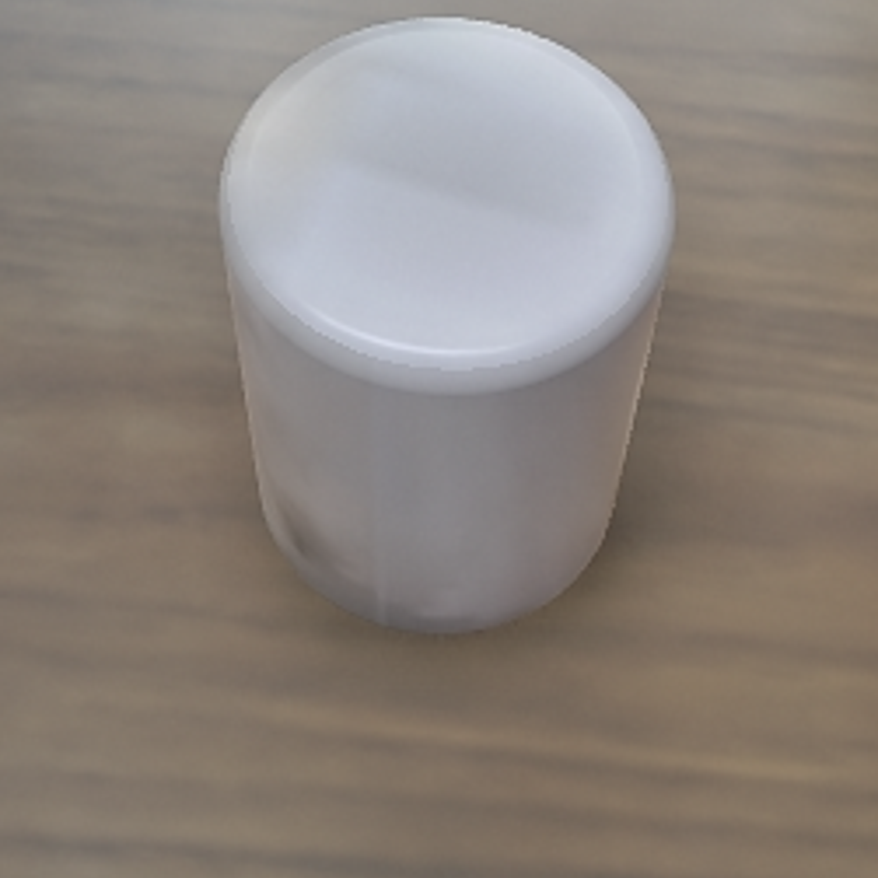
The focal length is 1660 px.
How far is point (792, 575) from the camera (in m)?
0.155
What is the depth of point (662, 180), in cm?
12.0
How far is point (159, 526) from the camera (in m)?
0.153
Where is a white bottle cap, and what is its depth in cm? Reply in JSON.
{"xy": [466, 211], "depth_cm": 11.6}
